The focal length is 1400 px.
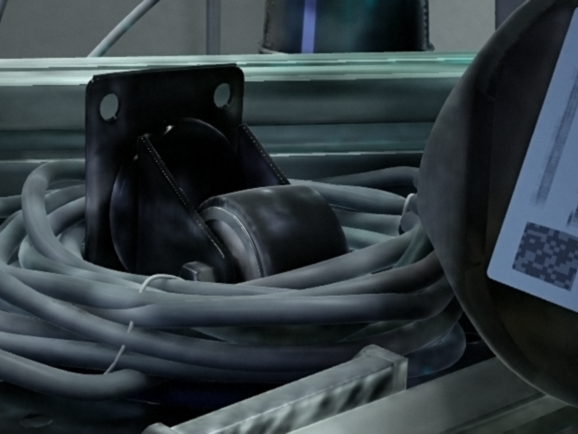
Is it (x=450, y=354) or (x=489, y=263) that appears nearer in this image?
(x=489, y=263)

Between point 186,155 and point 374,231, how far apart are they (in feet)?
0.177

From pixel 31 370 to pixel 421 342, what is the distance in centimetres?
7.4

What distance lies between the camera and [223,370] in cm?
26.4

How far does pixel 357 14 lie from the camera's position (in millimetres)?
520

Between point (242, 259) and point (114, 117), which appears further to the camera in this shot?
point (114, 117)

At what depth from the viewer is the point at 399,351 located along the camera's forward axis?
0.873 feet

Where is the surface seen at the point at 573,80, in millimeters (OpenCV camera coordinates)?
(30, -15, 149)

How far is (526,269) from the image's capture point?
149 mm

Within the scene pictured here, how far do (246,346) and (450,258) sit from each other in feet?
0.350

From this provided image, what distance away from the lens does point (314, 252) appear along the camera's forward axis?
28.2 cm

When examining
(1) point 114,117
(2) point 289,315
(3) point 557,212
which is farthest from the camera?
(1) point 114,117

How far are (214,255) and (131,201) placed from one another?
0.033 m

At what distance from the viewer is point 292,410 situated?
178mm

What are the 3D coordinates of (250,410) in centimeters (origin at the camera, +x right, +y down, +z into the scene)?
(-0.5, 2.4, 17.6)

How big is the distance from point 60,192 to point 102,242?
0.032m

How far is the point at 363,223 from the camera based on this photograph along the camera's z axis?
0.344m

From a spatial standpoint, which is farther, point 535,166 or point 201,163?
point 201,163

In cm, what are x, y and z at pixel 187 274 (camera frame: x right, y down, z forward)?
(-2.1, 1.2, 28.4)

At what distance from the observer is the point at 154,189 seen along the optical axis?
0.991ft

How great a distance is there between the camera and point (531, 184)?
149 mm

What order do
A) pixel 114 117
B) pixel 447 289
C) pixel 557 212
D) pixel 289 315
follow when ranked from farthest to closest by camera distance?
pixel 114 117 > pixel 447 289 > pixel 289 315 > pixel 557 212

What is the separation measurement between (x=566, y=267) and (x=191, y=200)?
0.177m
